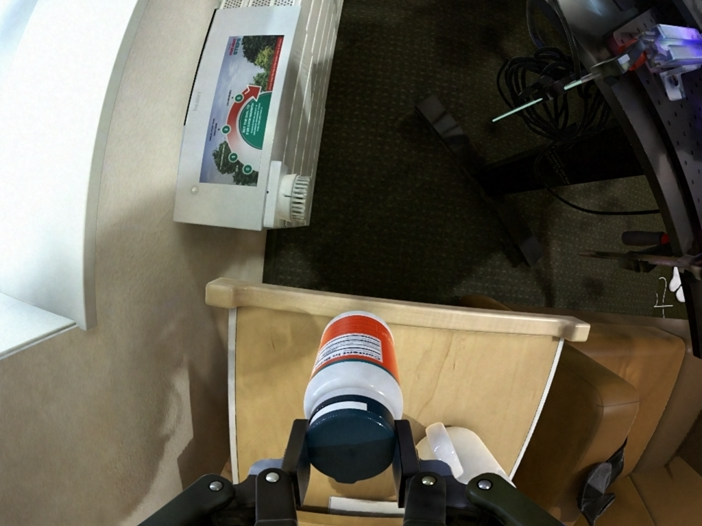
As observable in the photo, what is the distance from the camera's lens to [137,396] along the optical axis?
0.300 meters

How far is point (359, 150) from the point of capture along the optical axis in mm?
934

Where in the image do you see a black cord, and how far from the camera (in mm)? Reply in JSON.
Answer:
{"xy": [576, 69], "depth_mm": 229}

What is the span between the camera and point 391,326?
0.290 meters

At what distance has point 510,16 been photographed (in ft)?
2.857

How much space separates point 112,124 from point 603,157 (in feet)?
2.026

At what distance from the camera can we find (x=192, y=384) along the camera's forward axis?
0.456m

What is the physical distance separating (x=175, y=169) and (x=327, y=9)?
460 millimetres

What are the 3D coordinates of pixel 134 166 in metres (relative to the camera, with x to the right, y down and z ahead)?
(-0.218, -0.097, 0.269)

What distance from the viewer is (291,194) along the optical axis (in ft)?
1.225

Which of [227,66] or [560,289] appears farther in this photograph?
[560,289]

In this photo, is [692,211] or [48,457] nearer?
[48,457]

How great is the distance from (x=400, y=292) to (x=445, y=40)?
860mm

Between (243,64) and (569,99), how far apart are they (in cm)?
115.3

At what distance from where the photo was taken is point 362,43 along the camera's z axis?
2.919ft

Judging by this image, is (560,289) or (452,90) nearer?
(452,90)

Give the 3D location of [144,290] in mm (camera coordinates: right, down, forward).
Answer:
(-231, 31, 317)

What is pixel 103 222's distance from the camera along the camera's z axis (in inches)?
9.30
